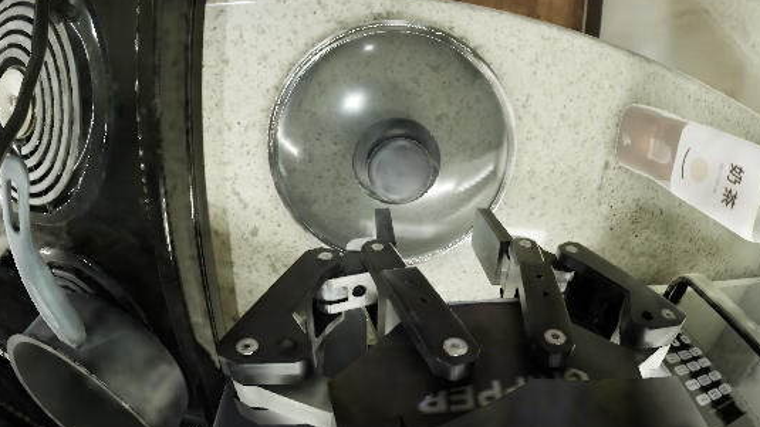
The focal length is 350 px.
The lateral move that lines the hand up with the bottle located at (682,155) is 19.5cm right.
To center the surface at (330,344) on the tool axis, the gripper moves 5.7cm left and 11.8cm down.
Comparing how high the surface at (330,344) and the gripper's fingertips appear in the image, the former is lower.
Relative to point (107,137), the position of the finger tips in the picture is lower.
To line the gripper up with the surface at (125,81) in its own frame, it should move 19.8cm left and 7.8cm up.
